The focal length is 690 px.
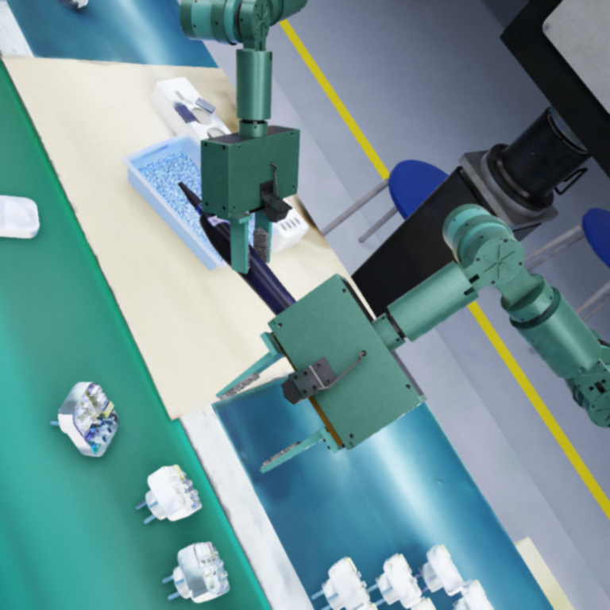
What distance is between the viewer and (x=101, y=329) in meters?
0.918

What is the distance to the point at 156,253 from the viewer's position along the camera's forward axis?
1.024 m

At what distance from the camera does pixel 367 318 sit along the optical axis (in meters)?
0.672

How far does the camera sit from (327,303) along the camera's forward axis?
0.684 metres

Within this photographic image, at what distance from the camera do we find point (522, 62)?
39.98 inches

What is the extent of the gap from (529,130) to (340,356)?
599 millimetres

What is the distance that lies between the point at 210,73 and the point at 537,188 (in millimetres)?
647

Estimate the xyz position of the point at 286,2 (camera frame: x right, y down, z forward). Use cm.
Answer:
(-2.4, -39.1, 89.7)

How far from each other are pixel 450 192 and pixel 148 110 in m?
0.531

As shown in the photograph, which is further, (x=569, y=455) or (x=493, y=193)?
(x=569, y=455)

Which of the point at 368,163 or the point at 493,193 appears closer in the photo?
the point at 493,193

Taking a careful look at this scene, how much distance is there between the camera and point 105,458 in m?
0.827

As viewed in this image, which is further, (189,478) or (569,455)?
(569,455)

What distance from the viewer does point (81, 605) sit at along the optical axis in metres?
0.730

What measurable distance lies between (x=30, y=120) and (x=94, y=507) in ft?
1.937

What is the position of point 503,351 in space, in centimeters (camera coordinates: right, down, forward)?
(74.4, 17.4, 259.4)

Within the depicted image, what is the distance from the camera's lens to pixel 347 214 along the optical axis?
2.124 m
